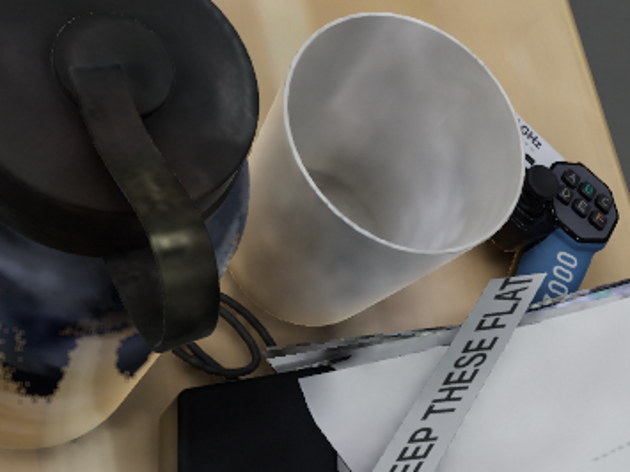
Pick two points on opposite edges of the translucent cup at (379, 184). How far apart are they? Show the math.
True size: about 13.4 cm
Edge pixels: (316, 326), (448, 33)
Size in pixels = sqrt((448 - 316)^2 + (326 - 33)^2) = 321 px
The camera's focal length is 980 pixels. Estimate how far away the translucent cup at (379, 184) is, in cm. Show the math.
Depth = focal length * true size / size in pixels = 980 * 13.4 / 321 = 40.9 cm
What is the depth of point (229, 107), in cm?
22.7
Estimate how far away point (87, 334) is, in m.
0.247
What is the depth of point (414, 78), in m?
0.403
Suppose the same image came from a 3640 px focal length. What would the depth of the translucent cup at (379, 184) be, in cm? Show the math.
Depth = focal length * true size / size in pixels = 3640 * 13.4 / 321 = 152.0 cm
